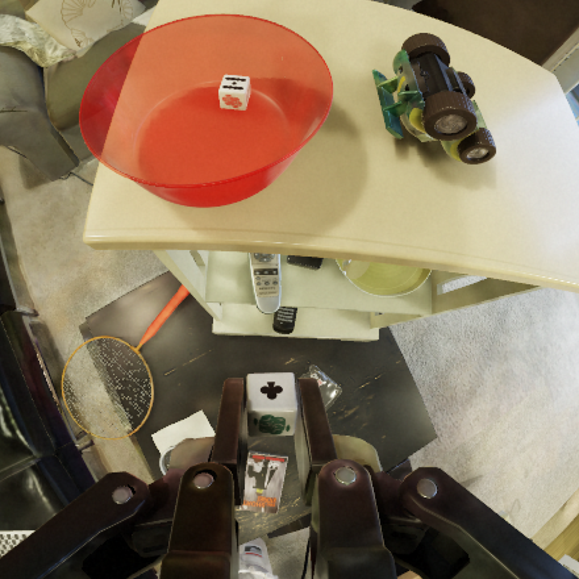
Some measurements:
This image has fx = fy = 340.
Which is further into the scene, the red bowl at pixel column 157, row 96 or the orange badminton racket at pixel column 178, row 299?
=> the orange badminton racket
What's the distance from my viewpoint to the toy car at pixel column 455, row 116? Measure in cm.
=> roughly 14.8 cm
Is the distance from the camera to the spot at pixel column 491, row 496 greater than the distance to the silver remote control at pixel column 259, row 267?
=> yes
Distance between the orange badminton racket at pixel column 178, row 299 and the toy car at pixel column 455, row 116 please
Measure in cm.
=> roughly 81.6 cm
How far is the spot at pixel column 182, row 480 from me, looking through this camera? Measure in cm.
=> roughly 6.3 cm
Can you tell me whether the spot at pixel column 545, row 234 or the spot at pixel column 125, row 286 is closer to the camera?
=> the spot at pixel column 545, row 234
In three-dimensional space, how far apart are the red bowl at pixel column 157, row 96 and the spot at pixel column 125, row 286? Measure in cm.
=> roughly 125.7 cm
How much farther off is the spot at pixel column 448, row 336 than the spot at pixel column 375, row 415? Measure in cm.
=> roughly 49.0 cm
